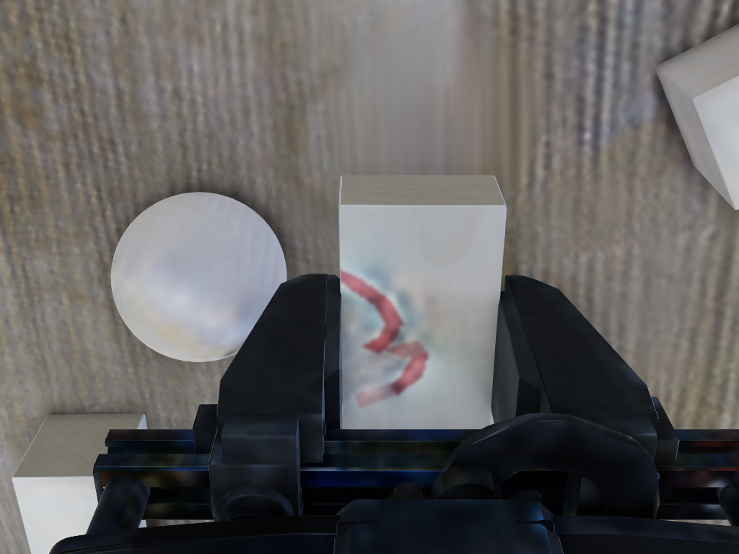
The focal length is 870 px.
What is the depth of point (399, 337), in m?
0.16
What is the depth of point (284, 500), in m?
0.12
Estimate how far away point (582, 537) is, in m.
0.11
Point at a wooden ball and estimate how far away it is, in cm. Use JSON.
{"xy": [181, 282], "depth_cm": 19.5}
